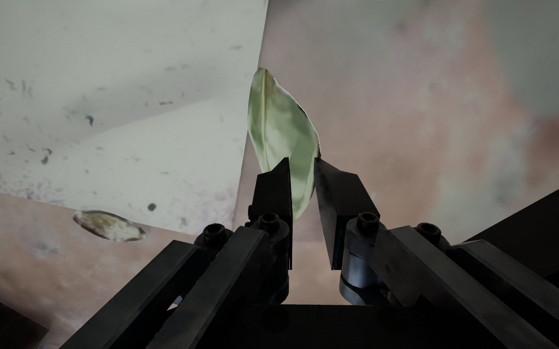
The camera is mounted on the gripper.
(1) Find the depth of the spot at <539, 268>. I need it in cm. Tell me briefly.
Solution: The camera depth at the spot at <539, 268> is 13.2 centimetres.
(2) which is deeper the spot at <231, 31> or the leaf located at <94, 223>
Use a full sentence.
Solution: Between the spot at <231, 31> and the leaf located at <94, 223>, the one lying at greater depth is the leaf located at <94, 223>.
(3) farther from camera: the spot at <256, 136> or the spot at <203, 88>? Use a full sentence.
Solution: Given the spot at <256, 136> and the spot at <203, 88>, the farther one from the lens is the spot at <203, 88>.
